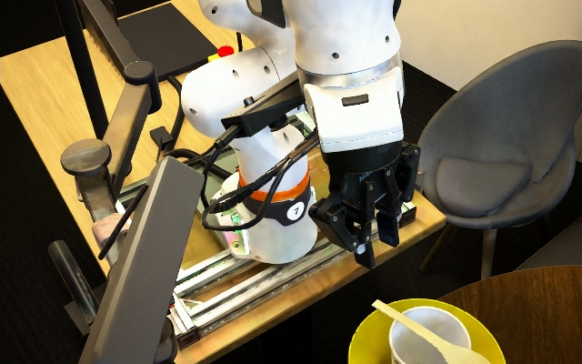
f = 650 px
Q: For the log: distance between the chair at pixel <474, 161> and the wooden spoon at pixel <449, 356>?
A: 130.9 centimetres
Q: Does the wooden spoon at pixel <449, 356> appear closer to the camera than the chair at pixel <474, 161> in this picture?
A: yes
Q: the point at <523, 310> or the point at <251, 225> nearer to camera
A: the point at <251, 225>
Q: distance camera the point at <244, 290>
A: 112.1 centimetres
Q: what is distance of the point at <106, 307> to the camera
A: 36.9 centimetres
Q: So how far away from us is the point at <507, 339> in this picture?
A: 82.1 centimetres
